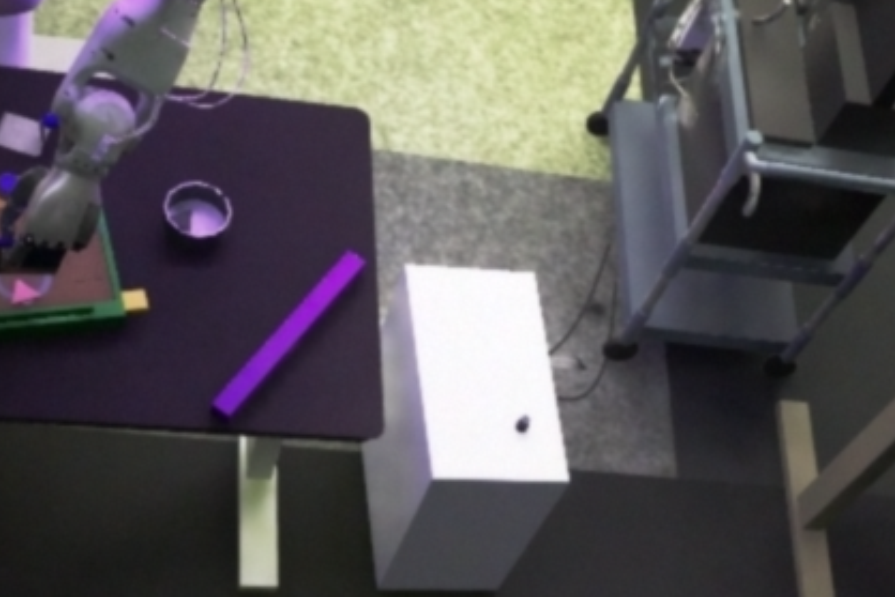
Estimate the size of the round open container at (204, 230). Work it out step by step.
Actual size ≈ 11.0 cm
Edge pixels: (185, 250), (207, 184)
Size in the image = √((207 − 185)² + (250 − 184)²) = 70 px
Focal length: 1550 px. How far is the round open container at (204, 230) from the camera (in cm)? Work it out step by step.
Distance = focal length × actual size ÷ size in the image = 1550 × 11.0 ÷ 70 = 243.6 cm
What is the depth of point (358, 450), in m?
3.13
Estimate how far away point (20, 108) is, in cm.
237.1
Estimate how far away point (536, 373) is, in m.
2.72
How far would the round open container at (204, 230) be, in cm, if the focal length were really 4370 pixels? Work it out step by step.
Distance = focal length × actual size ÷ size in the image = 4370 × 11.0 ÷ 70 = 686.7 cm
